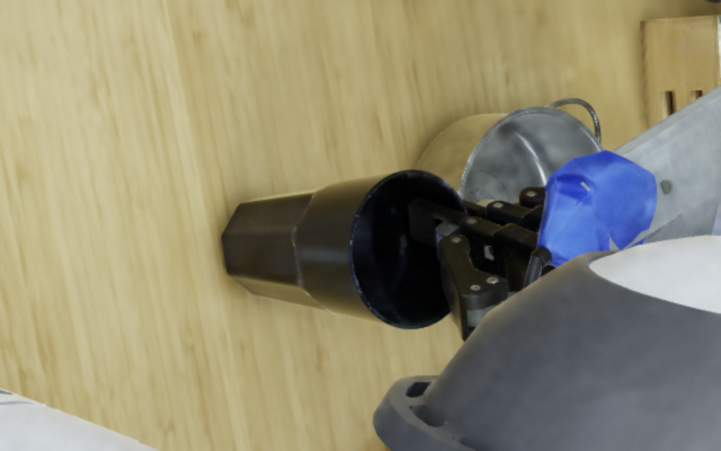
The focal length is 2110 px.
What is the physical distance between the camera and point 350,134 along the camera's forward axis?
1161 mm

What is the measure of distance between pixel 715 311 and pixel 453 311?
0.60m

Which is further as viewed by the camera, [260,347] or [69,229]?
[260,347]

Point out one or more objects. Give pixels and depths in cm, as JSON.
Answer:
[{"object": "black cup", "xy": [335, 244], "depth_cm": 100.6}]

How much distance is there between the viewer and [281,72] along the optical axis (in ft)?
3.71

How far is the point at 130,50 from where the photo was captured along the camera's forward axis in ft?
3.53

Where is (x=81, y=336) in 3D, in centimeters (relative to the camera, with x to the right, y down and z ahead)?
(-14.1, 5.6, 106.4)

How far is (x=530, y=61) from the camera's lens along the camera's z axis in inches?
48.74

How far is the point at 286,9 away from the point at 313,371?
0.20 meters

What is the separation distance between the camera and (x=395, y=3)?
3.862 ft

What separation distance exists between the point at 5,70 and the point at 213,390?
8.07 inches

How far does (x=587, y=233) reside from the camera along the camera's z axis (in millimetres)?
854

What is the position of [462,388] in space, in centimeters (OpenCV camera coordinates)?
(2.0, 3.1, 40.4)

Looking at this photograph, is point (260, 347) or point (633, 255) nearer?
point (633, 255)

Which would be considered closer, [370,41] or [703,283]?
[703,283]

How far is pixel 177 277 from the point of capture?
1097 mm

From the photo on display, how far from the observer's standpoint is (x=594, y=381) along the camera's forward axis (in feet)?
1.26

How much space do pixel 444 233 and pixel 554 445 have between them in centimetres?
64.1
